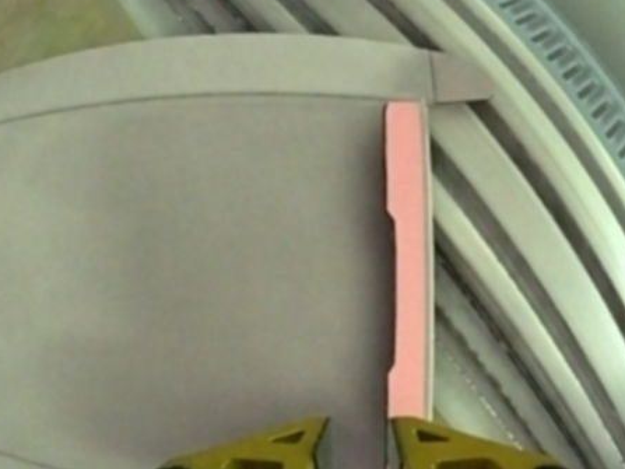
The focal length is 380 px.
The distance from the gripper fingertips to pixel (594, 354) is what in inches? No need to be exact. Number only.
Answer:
4
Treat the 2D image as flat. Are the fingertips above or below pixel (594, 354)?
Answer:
below
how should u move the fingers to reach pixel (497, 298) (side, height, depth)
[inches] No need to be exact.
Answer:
right 2, up 0 and forward 2
